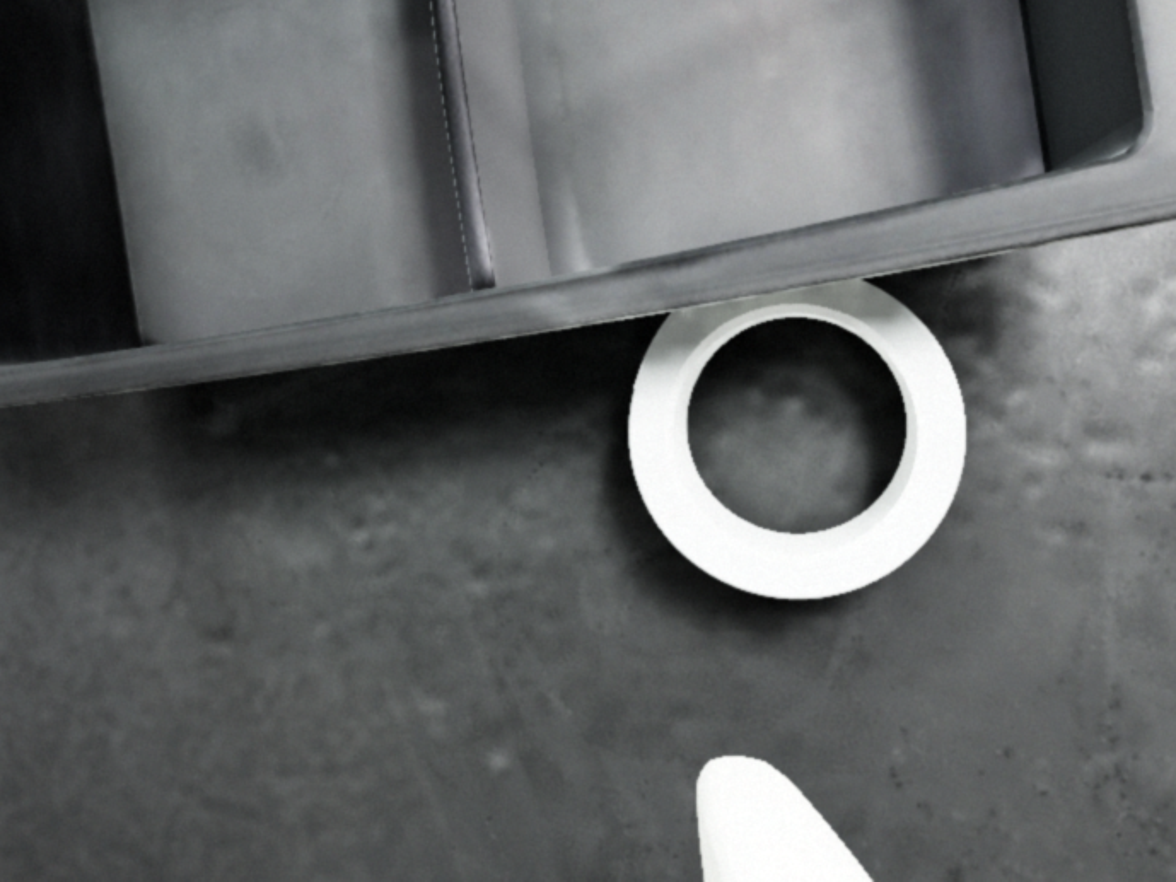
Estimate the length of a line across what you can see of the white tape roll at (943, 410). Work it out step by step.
Real size ~ 4.7 cm
Opposite edges: (633, 474), (964, 417)
Size in pixels = sqrt((964 - 633)**2 + (474 - 417)**2) = 336 px
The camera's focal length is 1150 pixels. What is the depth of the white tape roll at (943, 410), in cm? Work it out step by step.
Distance = focal length * real size / size in pixels = 1150 * 4.7 / 336 = 16.1 cm
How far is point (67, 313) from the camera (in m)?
0.18
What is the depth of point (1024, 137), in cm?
17.2
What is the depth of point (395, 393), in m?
0.19
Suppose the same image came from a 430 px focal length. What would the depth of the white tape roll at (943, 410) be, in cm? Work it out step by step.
Distance = focal length * real size / size in pixels = 430 * 4.7 / 336 = 6.0 cm
